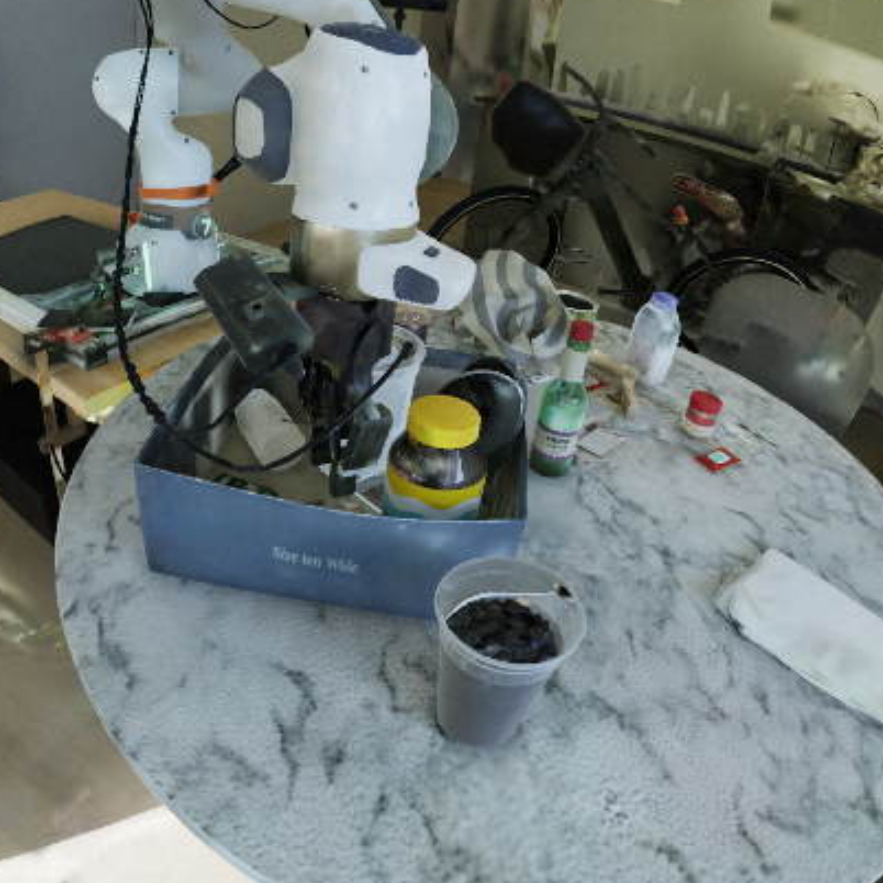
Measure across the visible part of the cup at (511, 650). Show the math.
Physical size ~ 8.5 cm
Opposite edges: (439, 652), (575, 649)
Size in the image = sqrt((575 - 439)**2 + (652 - 649)**2) = 136 px
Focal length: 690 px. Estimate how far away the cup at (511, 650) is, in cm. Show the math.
Distance from the camera = focal length * physical size / size in the image = 690 * 8.5 / 136 = 43.1 cm
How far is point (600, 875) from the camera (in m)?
0.39
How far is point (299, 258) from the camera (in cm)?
44.7
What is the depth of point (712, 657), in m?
0.55
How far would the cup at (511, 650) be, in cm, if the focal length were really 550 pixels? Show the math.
Distance from the camera = focal length * physical size / size in the image = 550 * 8.5 / 136 = 34.4 cm
